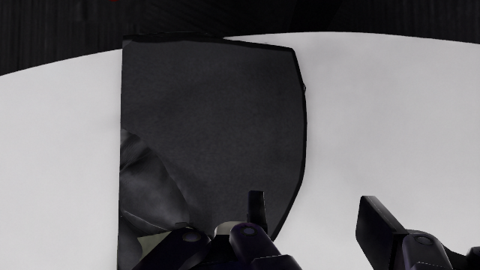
Operator: Up or down, and how much, to bring the fingers in line with the spot at pixel [117, 63] in the wrist camera picture?
Robot: up by 2.3in
Operator: The spot at pixel [54, 199] closer than 4in to the fingertips? Write 1 for yes and 0 for no.
Robot: 0
Operator: Fingertips: closer than 11in to the spot at pixel [130, 151]? Write 1 for yes and 0 for no.
Robot: 1
Operator: In the approach direction, what's the distance between the fingertips and the spot at pixel [117, 63]?
Robot: 5.8in
Operator: What lateral correction lines the TCP up with the spot at pixel [117, 63]?
Robot: left by 5.3in
